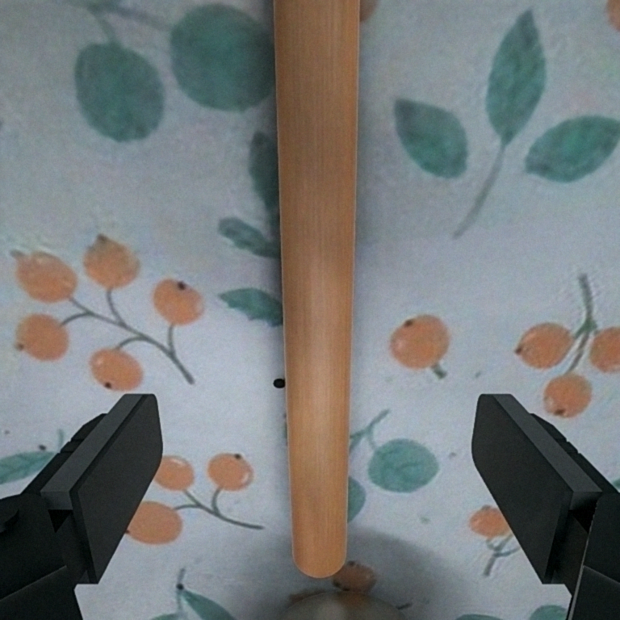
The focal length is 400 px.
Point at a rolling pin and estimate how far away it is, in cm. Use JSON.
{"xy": [324, 119], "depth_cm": 12.0}
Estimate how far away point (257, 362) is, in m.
0.174
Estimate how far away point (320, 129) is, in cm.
12.1
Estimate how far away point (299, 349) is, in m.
0.145
